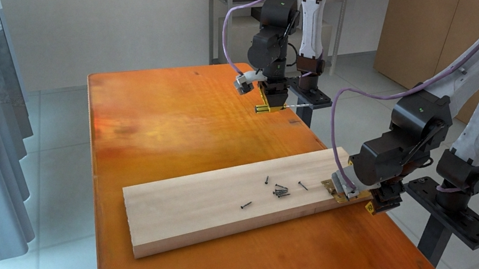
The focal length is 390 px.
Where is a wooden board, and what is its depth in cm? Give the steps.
Location: (169, 202)
Endpoints: (128, 220), (322, 183)
Span in pixels = sqrt((322 - 128)^2 + (220 - 183)^2) = 197 px
Physical span ≈ 42.0 cm
Depth = focal length * physical span / span in pixels = 390 * 42.0 / 197 = 83.1 cm
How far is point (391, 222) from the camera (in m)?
0.85
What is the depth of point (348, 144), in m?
2.50
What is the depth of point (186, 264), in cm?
71.5
